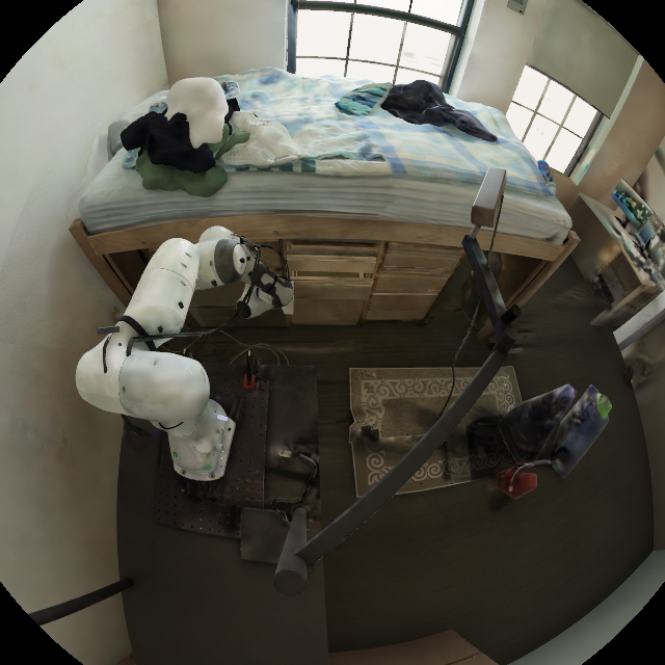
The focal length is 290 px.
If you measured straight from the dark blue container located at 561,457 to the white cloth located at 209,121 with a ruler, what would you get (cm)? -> 231.0 cm.
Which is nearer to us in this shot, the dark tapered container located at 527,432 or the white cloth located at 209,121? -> The white cloth.
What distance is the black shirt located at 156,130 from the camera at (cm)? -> 56.1 cm.
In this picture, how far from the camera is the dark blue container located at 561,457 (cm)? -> 125.3 cm.
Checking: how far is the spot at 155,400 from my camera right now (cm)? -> 33.7 cm.
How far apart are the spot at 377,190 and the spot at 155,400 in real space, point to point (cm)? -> 79.4 cm.
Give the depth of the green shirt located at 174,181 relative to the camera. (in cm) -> 68.6 cm.
